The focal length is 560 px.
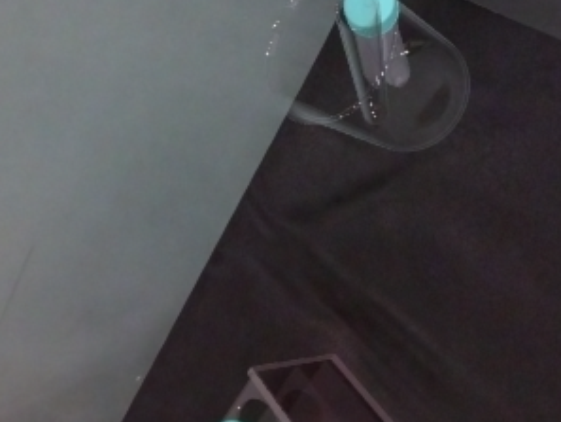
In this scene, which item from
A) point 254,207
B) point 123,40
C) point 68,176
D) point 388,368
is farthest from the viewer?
point 68,176

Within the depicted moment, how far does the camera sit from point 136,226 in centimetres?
75.2

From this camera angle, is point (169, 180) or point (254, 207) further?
point (169, 180)

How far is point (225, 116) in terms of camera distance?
0.744 meters

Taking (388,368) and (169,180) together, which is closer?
(388,368)

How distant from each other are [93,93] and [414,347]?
44.6cm

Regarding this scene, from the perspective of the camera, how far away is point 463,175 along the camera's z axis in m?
0.310

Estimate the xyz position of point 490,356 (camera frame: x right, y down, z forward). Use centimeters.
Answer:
(10.6, 7.3, 29.3)

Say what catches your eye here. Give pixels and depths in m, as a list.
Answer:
- clear glass beaker (435, 105): 0.280 m
- glass test tube (363, 14): 0.204 m

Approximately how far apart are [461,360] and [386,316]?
48 mm

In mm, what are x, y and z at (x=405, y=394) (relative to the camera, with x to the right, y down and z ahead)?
(69, 100, 320)

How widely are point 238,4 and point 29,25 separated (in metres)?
0.245

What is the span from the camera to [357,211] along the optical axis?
0.352 m

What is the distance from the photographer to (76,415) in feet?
2.922

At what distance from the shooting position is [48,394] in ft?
2.702

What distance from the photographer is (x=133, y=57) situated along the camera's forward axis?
0.608 m

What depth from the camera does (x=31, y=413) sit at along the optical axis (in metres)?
0.823

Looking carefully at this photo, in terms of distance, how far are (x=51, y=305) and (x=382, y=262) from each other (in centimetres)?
54.0
